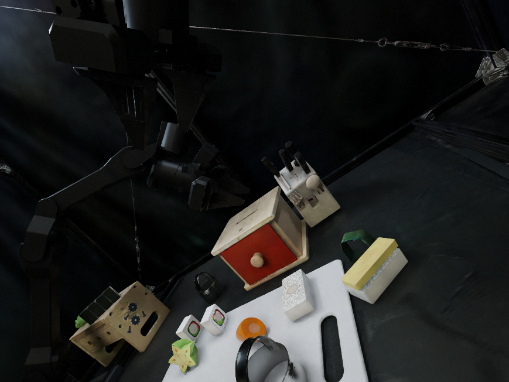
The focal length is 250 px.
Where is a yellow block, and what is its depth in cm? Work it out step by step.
Position in the image: (352, 280)
Edges: (348, 286), (390, 238)
Span in the image = √((390 − 348)² + (286 − 238)²) = 64 px
Physical span ≈ 7.8 cm
Depth = focal length × physical span ÷ span in the image = 250 × 7.8 ÷ 64 = 30.5 cm
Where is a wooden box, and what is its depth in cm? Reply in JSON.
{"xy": [270, 229], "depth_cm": 42.9}
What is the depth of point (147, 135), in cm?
24.6
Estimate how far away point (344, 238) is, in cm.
34.5
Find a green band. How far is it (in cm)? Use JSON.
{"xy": [364, 235], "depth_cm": 32.9}
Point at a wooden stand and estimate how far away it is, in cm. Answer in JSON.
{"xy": [131, 317], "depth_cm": 62.2}
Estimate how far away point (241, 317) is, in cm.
42.8
